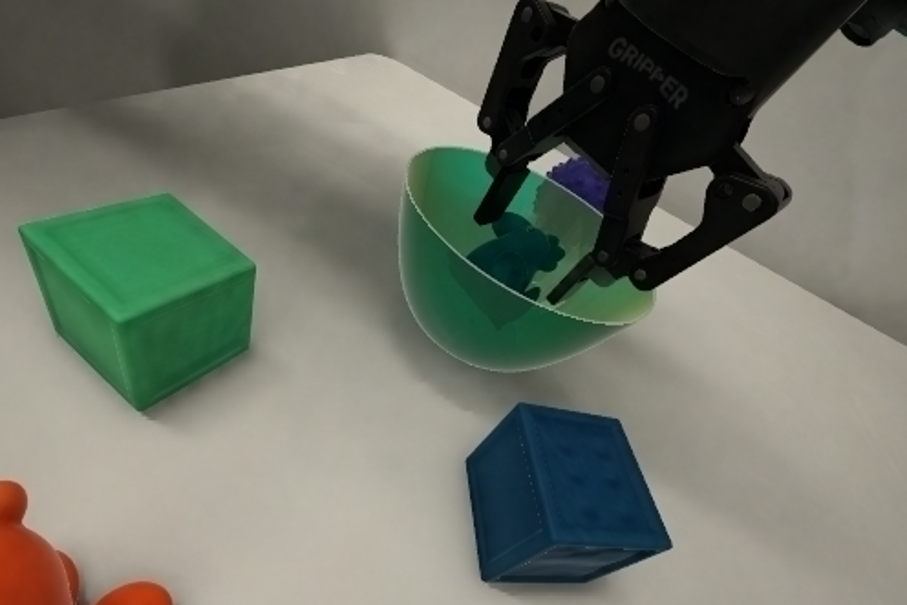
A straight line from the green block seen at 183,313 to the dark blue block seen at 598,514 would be 0.168 metres long.
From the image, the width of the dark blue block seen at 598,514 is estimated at 0.073 metres.
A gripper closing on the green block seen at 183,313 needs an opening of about 0.084 metres.
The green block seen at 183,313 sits 0.150 metres from the camera.
